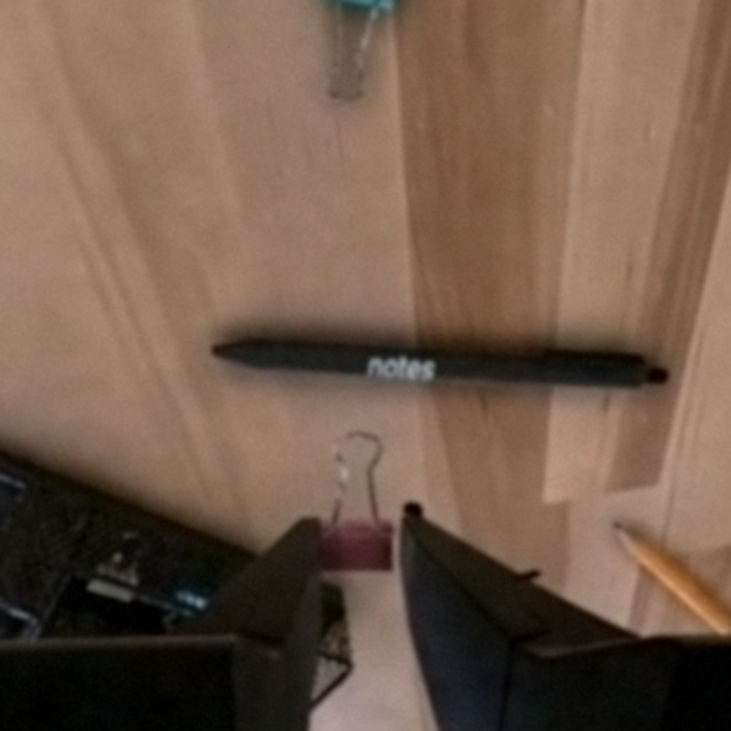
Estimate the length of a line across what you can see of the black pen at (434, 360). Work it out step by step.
Actual span ≈ 14.1 cm
Edges: (211, 349), (669, 373)
Span in pixels = √((669 - 211)² + (373 - 349)²) = 459 px
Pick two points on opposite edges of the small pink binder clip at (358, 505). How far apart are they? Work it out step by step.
Actual span ≈ 2.8 cm
Edges: (358, 431), (358, 573)
Span in pixels = 573 - 431 = 142 px
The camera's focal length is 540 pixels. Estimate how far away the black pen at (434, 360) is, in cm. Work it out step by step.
Distance = focal length · actual span / span in pixels = 540 · 14.1 / 459 = 16.6 cm
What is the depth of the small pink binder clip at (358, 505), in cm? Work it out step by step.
Distance = focal length · actual span / span in pixels = 540 · 2.8 / 142 = 10.6 cm
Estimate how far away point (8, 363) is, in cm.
15.9
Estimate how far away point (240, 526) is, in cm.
19.9
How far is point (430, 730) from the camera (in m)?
0.285
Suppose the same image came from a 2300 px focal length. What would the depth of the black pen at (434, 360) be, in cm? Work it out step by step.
Distance = focal length · actual span / span in pixels = 2300 · 14.1 / 459 = 70.7 cm
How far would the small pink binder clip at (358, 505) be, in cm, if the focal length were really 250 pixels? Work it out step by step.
Distance = focal length · actual span / span in pixels = 250 · 2.8 / 142 = 4.9 cm
